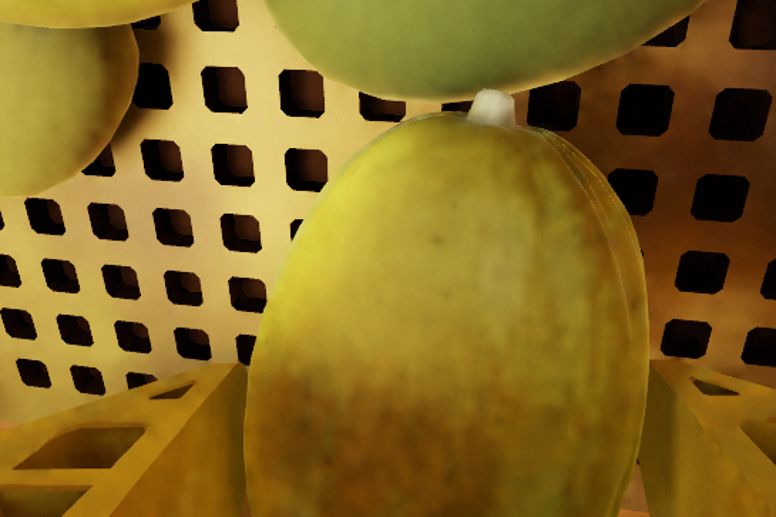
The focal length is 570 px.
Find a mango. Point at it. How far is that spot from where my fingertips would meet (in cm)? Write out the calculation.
Where the fingertips would meet: at (441, 379), depth ≈ 9.4 cm
Mango: at (460, 393), depth ≈ 6.2 cm
Forward = object depth − fingertip depth = 6.2 − 9.4 = -3.2 cm
Right of the fingertips ≈ 0.1 cm
Down from the fingertips ≈ -0.7 cm
Distance = √(forward² + right² + down²) = √((-3.2)² + 0.1² + (-0.7)²) = 3.3 cm
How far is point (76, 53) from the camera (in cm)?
11.1
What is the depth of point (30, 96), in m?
0.110
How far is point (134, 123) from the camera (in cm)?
14.4
